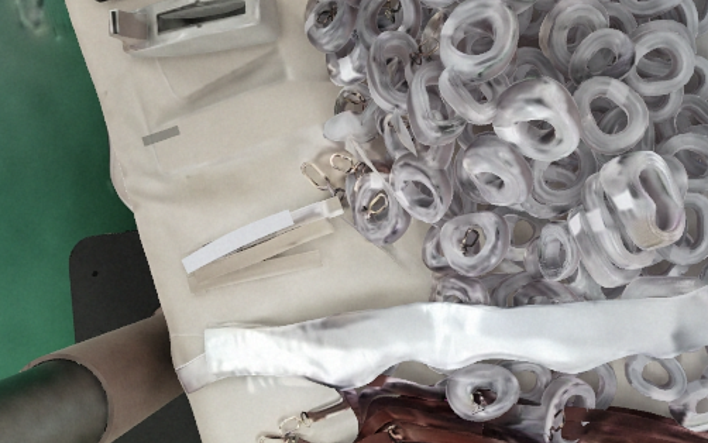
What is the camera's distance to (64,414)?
1045mm

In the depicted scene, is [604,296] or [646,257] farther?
[604,296]

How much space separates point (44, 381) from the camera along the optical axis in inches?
41.90

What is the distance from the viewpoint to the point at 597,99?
1.049 m

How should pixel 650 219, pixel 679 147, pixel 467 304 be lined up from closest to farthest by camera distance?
pixel 650 219, pixel 679 147, pixel 467 304

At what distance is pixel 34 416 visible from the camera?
98.2 centimetres

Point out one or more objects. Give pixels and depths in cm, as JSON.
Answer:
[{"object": "grey tape dispenser", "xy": [248, 16], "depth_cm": 111.5}, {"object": "strap coil", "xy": [395, 230], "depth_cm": 110.0}, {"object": "long white plastic strip", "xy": [339, 342], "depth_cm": 114.4}]

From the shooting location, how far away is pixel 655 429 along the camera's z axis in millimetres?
1120

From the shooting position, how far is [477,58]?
0.953m

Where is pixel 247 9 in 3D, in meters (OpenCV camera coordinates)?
(-0.141, -0.281, 1.115)

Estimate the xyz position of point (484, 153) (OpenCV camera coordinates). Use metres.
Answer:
(0.151, -0.079, 0.974)

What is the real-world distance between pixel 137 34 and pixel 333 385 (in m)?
0.558

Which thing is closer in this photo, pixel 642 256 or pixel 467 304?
pixel 642 256

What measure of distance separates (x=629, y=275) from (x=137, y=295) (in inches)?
43.83

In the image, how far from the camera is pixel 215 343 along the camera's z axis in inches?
47.80

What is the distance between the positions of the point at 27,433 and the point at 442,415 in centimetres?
52.9

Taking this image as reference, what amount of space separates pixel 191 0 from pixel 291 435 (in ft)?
2.046

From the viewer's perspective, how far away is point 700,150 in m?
1.035
